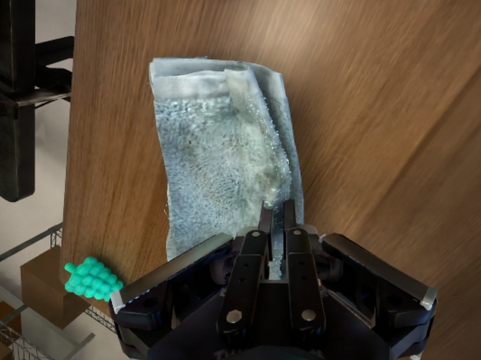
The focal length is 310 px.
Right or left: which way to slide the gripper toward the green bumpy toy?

Left.

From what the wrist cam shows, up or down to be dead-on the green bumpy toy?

Down.

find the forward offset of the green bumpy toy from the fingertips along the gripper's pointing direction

10 centimetres.

